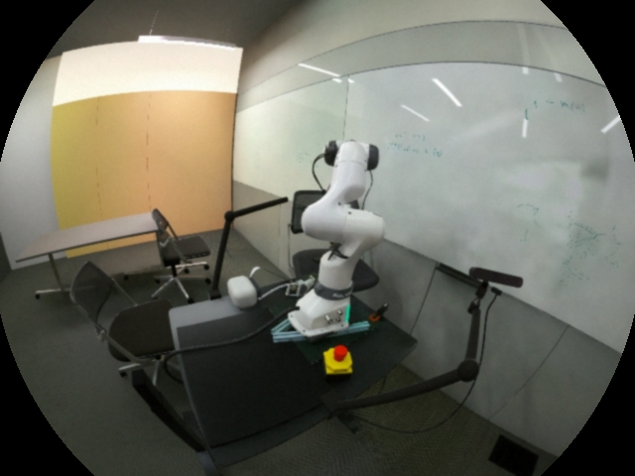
What's the length of the vector from the spot at pixel (204, 463) to the stop button at pixel (339, 366) in mm?
Answer:
1011 mm
What's the length of the vector from the marker tray at pixel (452, 271) to the spot at pixel (348, 339) in mm?
Answer:
807 mm
What's the length of the vector from the spot at pixel (479, 236) to the spot at pixel (506, 349) in mm?
Answer:
701 mm
What's the length of the vector from the spot at pixel (440, 335) to the spot at pixel (424, 469) in mm?
Answer:
891 mm
Say the depth of the marker tray at pixel (452, 271). Report lengths in mm.
Answer:
1121 mm
Which is closer to the camera if you compare the spot at pixel (506, 349) and the spot at pixel (440, 335)?
Answer:
The spot at pixel (506, 349)
Is the stop button at pixel (339, 366) less than 200 mm out from the lens? Yes or no?
Answer:
No
the depth at the spot at pixel (204, 463) in mm?
Answer:
613 mm
